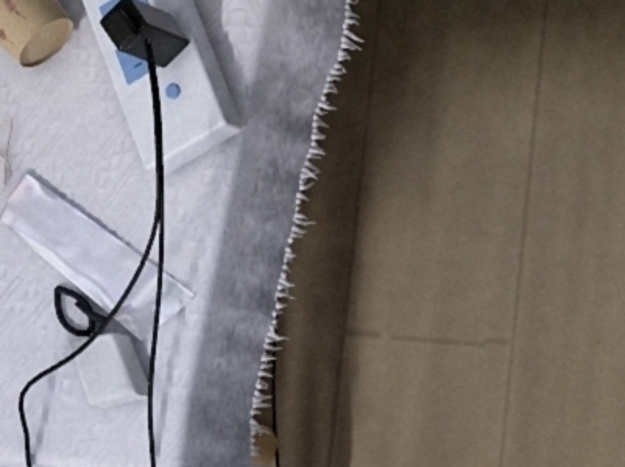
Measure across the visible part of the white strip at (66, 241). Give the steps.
Physical size ~ 4.6 cm
Edges: (51, 264), (85, 216)
Size in the image = sqrt((85 - 51)**2 + (264 - 216)**2) = 59 px
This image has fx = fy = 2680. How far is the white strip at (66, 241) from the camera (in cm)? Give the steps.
Distance = focal length * physical size / size in the image = 2680 * 4.6 / 59 = 208.9 cm
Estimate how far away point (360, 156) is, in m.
2.755
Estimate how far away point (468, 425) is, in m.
2.633
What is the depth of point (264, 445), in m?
2.703
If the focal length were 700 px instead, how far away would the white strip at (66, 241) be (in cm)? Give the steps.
Distance = focal length * physical size / size in the image = 700 * 4.6 / 59 = 54.6 cm
